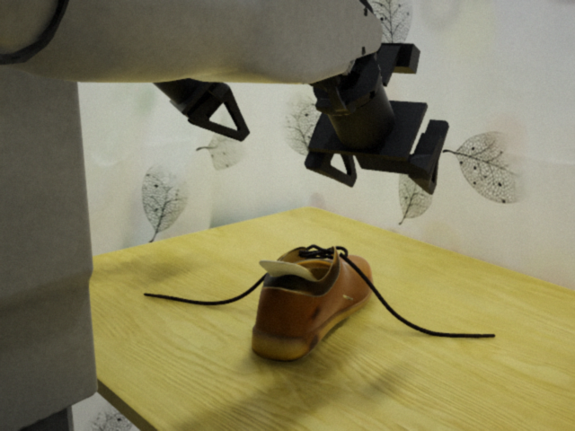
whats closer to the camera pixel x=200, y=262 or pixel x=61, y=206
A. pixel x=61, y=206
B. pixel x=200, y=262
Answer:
A.
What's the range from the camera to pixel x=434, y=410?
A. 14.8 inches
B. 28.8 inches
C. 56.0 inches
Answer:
B.
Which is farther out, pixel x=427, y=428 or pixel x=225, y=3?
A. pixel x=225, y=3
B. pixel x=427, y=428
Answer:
B.
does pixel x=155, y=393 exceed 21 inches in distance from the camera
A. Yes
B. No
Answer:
A.
